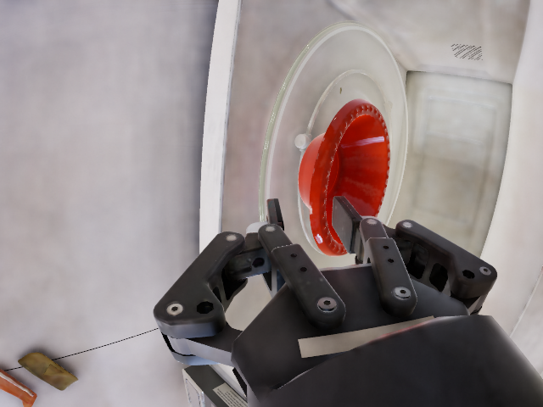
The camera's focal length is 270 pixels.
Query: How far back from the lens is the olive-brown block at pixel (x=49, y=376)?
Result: 16.6 centimetres
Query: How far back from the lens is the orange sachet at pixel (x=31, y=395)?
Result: 14.6 centimetres
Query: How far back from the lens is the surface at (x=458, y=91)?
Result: 38.8 centimetres
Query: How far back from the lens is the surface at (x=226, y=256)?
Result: 11.1 centimetres
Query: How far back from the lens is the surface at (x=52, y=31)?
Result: 12.4 centimetres
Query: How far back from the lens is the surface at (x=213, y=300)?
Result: 8.4 centimetres
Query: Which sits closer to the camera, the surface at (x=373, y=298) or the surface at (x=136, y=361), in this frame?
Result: the surface at (x=373, y=298)
